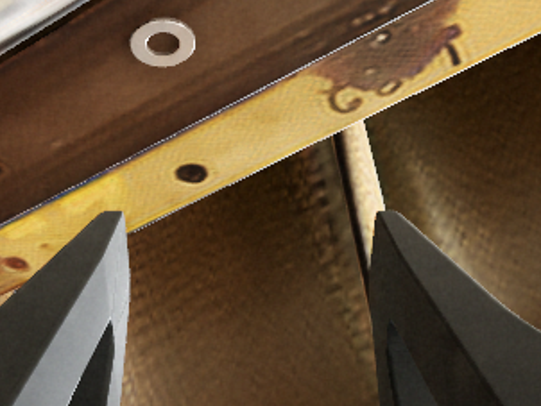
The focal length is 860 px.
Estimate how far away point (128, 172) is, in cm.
37.1
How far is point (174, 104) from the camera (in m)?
0.333
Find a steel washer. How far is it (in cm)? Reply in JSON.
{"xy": [144, 31], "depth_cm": 29.8}
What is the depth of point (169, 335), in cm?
44.2
